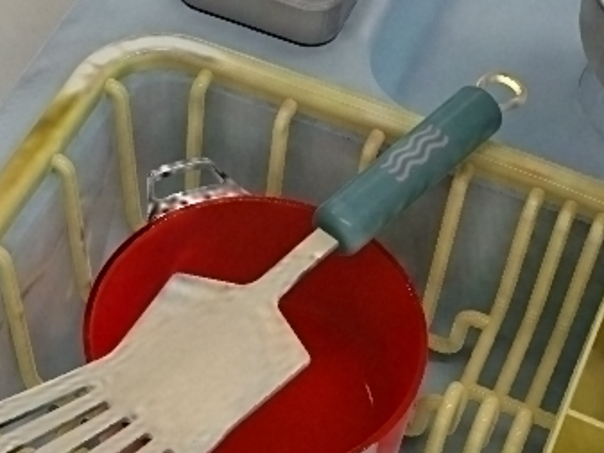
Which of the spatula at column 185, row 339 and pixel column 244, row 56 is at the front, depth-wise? spatula at column 185, row 339
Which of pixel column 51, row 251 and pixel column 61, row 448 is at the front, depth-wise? pixel column 61, row 448
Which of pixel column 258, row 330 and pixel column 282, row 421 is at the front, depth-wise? pixel column 258, row 330
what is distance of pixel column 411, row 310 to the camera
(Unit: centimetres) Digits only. 38.3
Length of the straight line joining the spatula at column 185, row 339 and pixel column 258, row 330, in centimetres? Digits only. 1.7
